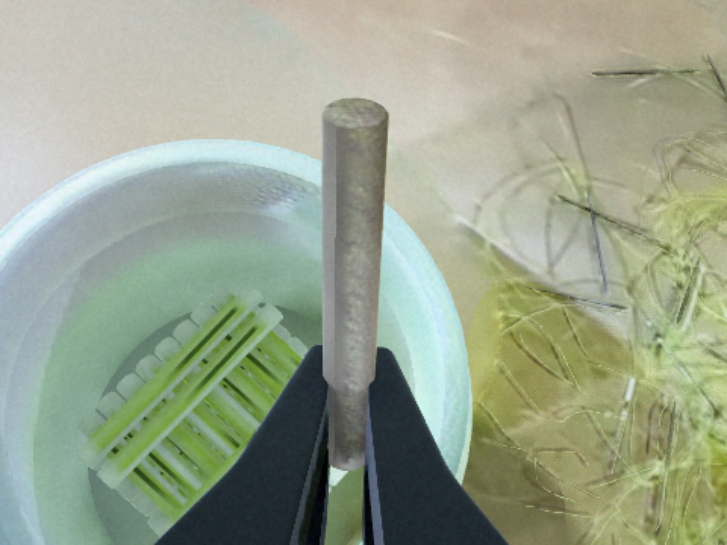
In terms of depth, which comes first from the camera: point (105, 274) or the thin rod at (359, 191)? the thin rod at (359, 191)
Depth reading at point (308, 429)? 83 millimetres
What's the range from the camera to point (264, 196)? 166 millimetres
